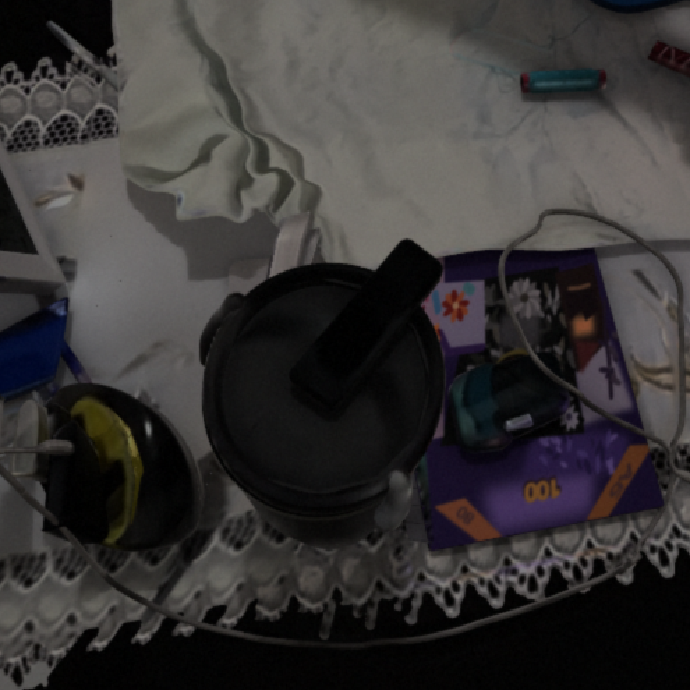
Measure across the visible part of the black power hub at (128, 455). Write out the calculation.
True size ≈ 10.4 cm
Edge pixels: (99, 383), (165, 547)
Apparent size = √((165 - 99)² + (547 - 383)²) = 177 px
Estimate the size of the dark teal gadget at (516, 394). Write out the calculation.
True size ≈ 6.4 cm
Edge pixels: (454, 424), (551, 379)
Apparent size = √((551 - 454)² + (424 - 379)²) = 107 px
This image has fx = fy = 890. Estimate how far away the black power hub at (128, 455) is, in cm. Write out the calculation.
Distance = focal length · true size / apparent size = 890 · 10.4 / 177 = 52.3 cm
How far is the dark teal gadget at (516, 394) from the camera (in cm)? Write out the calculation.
Distance = focal length · true size / apparent size = 890 · 6.4 / 107 = 53.2 cm
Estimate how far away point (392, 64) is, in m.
0.641
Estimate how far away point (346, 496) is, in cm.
31.8
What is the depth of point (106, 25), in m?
0.667
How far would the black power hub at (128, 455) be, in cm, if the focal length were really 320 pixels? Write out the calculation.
Distance = focal length · true size / apparent size = 320 · 10.4 / 177 = 18.8 cm
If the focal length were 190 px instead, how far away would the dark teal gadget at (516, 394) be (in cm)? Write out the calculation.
Distance = focal length · true size / apparent size = 190 · 6.4 / 107 = 11.4 cm
